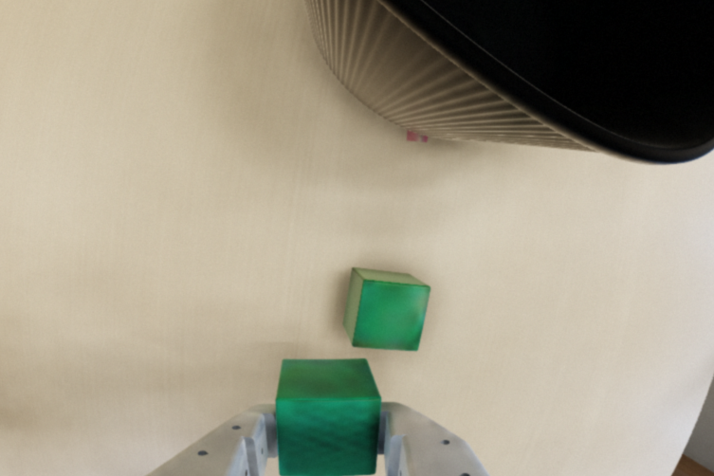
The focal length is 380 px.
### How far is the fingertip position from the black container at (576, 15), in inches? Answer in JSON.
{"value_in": 6.0}

